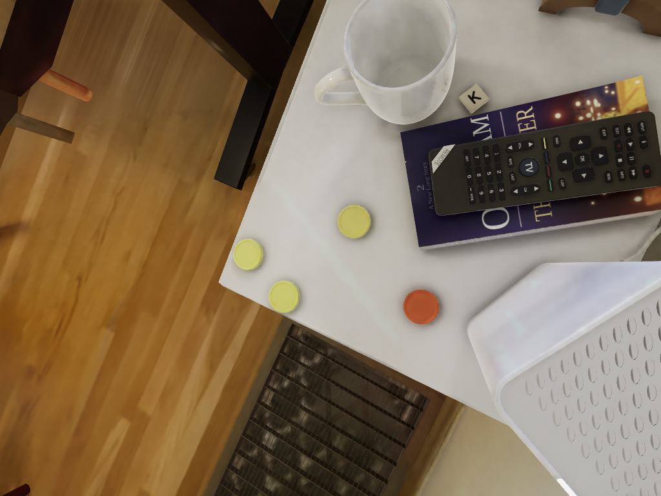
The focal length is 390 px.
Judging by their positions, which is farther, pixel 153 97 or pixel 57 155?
pixel 57 155

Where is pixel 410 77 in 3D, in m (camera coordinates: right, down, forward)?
(0.077, -0.163, 0.377)

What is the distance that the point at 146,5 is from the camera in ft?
4.013

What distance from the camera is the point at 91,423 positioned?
1223 millimetres

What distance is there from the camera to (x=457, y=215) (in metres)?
0.339

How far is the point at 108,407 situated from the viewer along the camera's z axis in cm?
120.9

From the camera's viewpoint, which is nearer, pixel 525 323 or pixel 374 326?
pixel 525 323

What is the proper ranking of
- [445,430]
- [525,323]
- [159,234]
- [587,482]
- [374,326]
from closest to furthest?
[587,482] → [525,323] → [374,326] → [445,430] → [159,234]

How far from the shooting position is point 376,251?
0.386m

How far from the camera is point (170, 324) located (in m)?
1.161

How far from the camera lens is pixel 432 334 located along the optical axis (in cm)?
37.0

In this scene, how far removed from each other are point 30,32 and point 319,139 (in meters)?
0.360

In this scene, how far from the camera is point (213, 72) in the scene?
3.783 feet

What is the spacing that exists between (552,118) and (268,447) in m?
1.090

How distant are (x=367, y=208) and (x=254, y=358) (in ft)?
2.682

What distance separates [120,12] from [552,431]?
1560 mm

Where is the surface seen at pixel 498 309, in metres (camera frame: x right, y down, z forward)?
(0.132, 0.048, 0.309)
